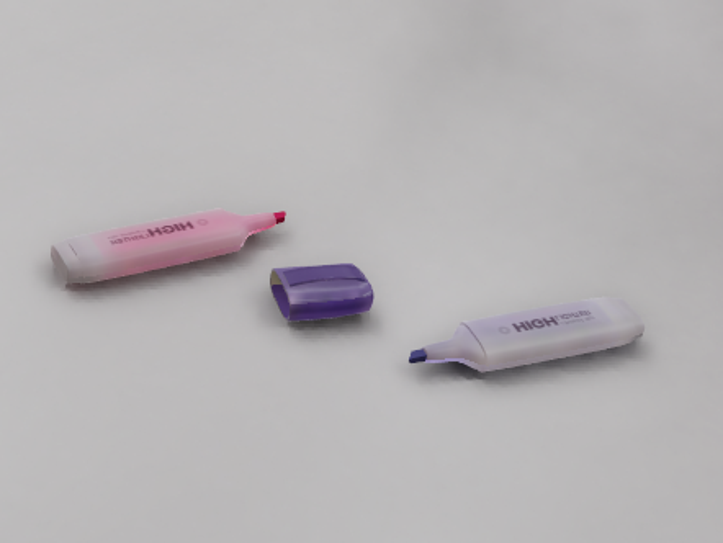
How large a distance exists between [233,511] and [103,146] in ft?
0.775

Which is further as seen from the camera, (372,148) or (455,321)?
(372,148)

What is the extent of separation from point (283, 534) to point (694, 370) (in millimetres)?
208

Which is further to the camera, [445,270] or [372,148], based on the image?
[372,148]

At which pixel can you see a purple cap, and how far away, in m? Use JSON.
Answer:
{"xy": [293, 285], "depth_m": 0.585}

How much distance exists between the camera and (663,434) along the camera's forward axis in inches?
22.67

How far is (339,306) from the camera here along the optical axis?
1.936ft

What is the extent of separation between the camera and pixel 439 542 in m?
0.509

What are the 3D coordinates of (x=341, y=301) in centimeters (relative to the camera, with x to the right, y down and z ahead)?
(-0.9, 1.3, 59.0)

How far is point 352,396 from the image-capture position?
56.2 cm

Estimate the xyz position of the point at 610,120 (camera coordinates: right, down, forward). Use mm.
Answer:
(132, -80, 771)

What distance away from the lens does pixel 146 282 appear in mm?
597

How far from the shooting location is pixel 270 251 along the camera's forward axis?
2.062 feet

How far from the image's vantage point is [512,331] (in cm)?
59.1

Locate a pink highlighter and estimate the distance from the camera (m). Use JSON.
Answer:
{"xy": [205, 234], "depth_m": 0.608}

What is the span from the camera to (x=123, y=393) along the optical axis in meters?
0.541

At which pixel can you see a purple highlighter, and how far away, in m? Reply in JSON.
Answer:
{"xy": [620, 326], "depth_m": 0.607}

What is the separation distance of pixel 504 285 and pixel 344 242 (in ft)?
0.242

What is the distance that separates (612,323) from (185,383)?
18.4 cm

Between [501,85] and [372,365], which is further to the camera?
[501,85]
